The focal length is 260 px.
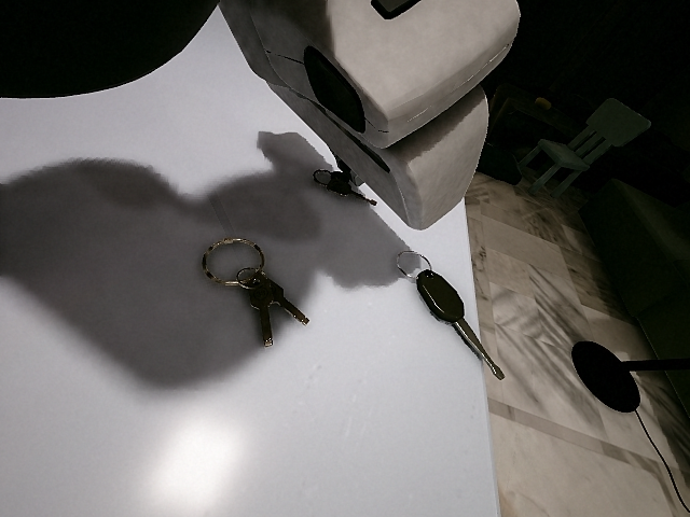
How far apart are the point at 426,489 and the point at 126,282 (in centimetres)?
20.1

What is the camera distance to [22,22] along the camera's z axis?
0.101ft

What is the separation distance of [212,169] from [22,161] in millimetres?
120

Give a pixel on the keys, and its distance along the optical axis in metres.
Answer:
(260,299), 0.165 metres

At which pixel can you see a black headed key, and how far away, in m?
(436, 295), 0.198 m

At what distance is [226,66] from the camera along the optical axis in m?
0.352

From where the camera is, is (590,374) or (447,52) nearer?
(447,52)

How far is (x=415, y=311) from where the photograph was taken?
19.6cm

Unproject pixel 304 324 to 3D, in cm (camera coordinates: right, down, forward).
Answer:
(-2.6, 4.2, 16.5)

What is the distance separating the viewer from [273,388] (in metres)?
0.142

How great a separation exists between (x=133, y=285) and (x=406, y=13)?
0.187 m

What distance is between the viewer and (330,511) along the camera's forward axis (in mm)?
119

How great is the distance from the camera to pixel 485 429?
159mm

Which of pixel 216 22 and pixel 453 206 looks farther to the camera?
pixel 216 22

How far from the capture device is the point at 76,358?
0.413 feet

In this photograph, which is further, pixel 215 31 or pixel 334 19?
pixel 215 31

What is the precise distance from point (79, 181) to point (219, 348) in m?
0.163

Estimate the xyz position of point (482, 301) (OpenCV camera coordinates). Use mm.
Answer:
(657, 203, 1240)

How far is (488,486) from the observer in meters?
0.141
